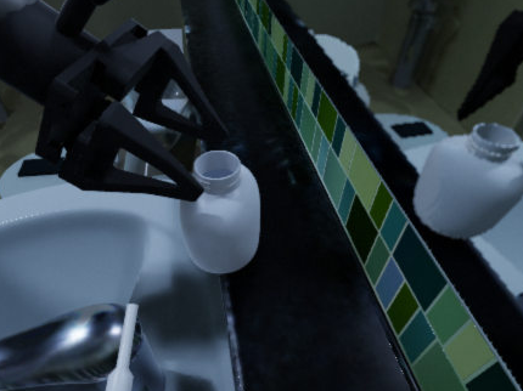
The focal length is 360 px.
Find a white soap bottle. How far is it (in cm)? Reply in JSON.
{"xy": [230, 191], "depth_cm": 26.3}
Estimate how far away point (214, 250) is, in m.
0.272
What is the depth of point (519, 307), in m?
0.154
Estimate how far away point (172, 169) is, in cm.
22.3
